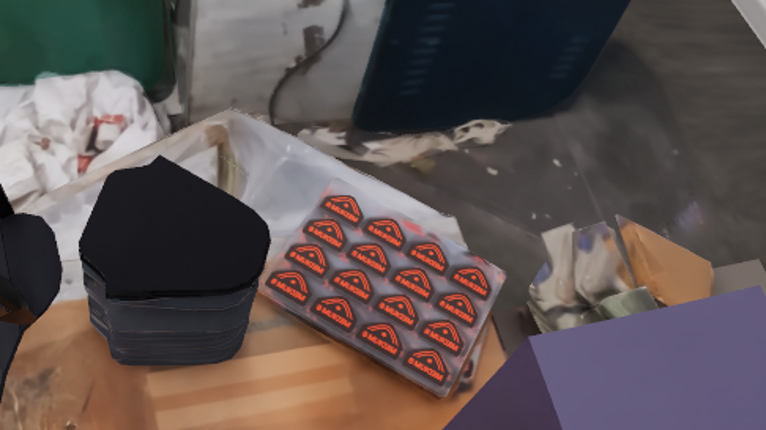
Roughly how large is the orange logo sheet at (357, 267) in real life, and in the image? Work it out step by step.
Actual size ≈ 18.0 cm
Edge pixels: (291, 230), (477, 336)
Size in pixels = sqrt((477 - 291)^2 + (336 - 230)^2) = 214 px
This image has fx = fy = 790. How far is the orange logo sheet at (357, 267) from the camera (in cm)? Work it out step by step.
Distance = focal length * actual size / size in pixels = 790 * 18.0 / 214 = 66.4 cm
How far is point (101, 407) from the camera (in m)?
0.575
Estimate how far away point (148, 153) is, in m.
1.182
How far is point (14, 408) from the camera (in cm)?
56.3
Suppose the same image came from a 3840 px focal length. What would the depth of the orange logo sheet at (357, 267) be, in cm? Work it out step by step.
Distance = focal length * actual size / size in pixels = 3840 * 18.0 / 214 = 323.0 cm
